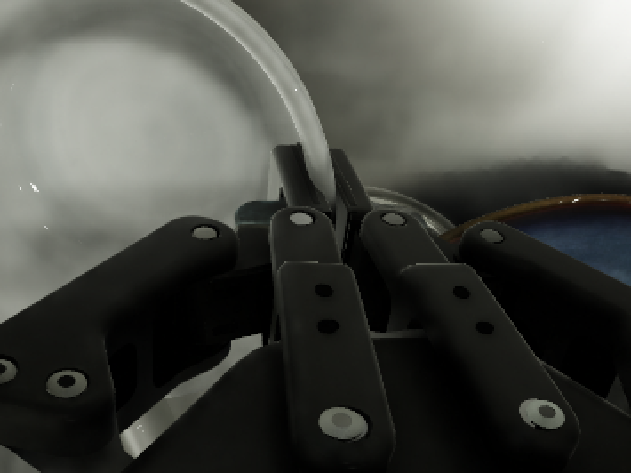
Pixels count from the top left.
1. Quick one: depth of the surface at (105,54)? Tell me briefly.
Depth: 6.9 inches.
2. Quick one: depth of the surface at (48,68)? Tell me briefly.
Depth: 7.1 inches.
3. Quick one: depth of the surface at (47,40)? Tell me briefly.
Depth: 6.9 inches.
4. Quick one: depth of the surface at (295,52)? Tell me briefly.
Depth: 8.9 inches.
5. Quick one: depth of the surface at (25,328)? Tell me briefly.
Depth: 3.5 inches.
